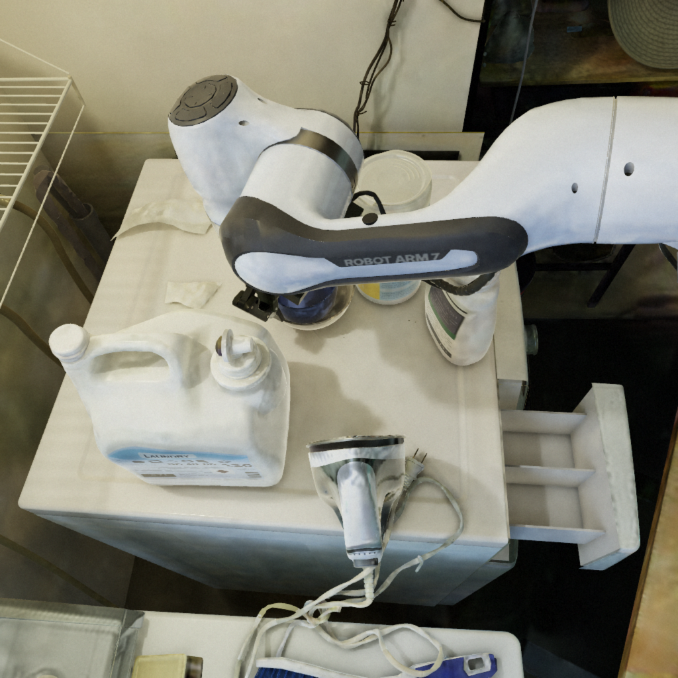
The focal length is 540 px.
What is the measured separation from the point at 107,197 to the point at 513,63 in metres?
1.015

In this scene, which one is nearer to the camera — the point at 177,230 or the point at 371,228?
the point at 371,228

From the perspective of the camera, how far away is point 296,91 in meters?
1.030

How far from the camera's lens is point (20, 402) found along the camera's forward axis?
3.682 feet

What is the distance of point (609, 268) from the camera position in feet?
6.034

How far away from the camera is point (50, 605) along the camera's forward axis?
628 mm

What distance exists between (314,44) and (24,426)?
0.956m

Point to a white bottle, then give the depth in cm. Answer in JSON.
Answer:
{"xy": [473, 319], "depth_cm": 68.7}

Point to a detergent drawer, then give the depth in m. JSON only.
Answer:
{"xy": [563, 487], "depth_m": 0.811}

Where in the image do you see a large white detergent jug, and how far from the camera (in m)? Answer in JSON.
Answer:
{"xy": [210, 428], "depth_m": 0.567}

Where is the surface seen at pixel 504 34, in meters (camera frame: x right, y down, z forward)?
(0.369, -0.680, 1.203)

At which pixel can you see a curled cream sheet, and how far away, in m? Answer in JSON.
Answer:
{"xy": [183, 217], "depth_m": 0.947}

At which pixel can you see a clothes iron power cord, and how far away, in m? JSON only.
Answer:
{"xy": [421, 480], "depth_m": 0.701}

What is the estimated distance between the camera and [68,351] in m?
0.538

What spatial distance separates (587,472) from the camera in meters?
0.747

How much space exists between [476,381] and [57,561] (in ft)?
3.558

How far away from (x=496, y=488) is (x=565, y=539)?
6.31 inches

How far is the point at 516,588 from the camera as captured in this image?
1.559m

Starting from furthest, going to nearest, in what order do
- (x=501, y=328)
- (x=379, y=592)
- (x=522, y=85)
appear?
(x=522, y=85) → (x=501, y=328) → (x=379, y=592)

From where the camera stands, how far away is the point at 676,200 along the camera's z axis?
0.371 metres

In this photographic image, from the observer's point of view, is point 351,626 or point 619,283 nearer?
point 351,626

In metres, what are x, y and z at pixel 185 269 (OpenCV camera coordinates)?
(-0.261, -0.119, 0.916)
